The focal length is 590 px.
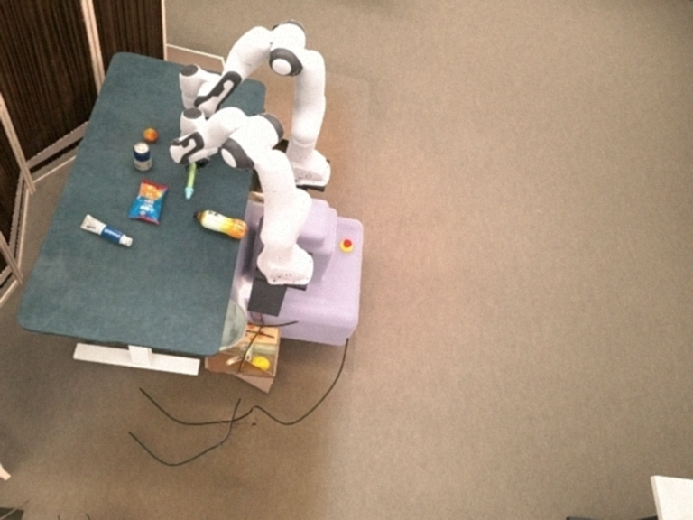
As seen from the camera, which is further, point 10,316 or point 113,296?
point 10,316

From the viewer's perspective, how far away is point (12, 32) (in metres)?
2.370

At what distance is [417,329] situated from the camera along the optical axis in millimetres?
3215

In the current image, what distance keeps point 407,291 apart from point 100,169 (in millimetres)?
1701

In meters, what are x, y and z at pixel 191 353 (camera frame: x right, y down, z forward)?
(-0.562, 0.339, 2.160)

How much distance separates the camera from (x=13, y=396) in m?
2.600

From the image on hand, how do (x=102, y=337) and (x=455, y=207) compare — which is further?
(x=455, y=207)

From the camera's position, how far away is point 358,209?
3.517m

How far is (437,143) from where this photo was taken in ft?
12.888

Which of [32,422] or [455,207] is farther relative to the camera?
[455,207]

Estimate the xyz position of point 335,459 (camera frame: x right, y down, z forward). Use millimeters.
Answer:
(-53, 934, 2781)

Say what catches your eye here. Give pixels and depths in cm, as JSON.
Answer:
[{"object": "drink bottle", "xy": [237, 226], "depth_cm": 236.9}]

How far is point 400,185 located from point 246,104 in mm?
1232

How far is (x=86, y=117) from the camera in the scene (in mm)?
3052

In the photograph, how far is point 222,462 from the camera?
266.3 centimetres

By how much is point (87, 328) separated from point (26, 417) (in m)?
0.791

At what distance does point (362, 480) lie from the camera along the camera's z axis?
9.065 ft

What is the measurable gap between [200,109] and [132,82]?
64.9cm
